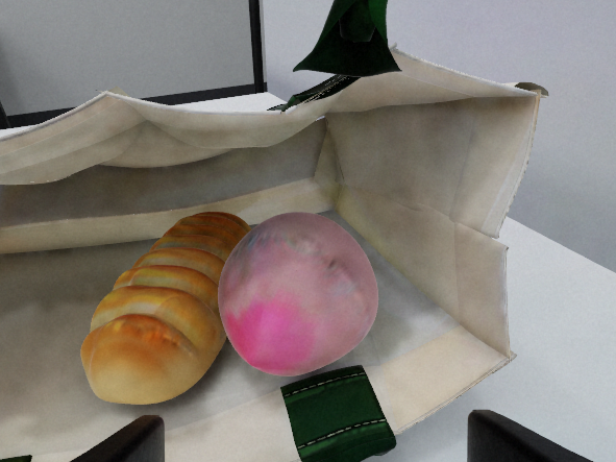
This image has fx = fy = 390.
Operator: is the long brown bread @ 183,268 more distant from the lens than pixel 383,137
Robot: no
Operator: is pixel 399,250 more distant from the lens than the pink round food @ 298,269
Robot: yes
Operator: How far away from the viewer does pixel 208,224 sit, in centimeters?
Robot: 26 centimeters
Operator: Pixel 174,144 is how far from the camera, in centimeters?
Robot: 27 centimeters
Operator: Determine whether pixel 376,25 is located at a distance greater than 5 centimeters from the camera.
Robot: yes
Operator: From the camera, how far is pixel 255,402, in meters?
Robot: 0.18 meters
